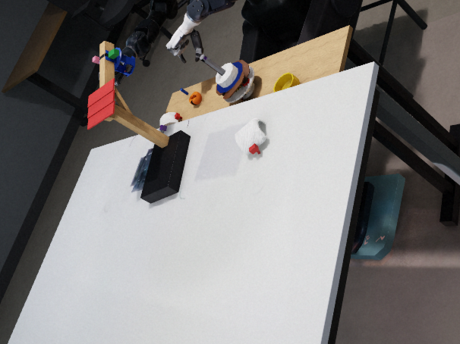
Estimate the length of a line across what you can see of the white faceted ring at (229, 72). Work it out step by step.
Physical span ~ 10.6 cm
Endpoints: (217, 90), (238, 61)
Span in the image = sqrt((238 - 217)**2 + (90 - 61)**2) = 36 px
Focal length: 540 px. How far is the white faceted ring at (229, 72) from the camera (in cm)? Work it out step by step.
Distance from the camera = focal length * physical span / span in the image = 540 * 10.6 / 36 = 159.0 cm
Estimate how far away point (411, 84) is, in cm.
210.5
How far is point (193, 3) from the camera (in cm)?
164.0
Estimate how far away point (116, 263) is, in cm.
155.8
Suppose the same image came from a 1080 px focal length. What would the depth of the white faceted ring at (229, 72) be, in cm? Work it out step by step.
Distance from the camera = focal length * physical span / span in the image = 1080 * 10.6 / 36 = 318.0 cm
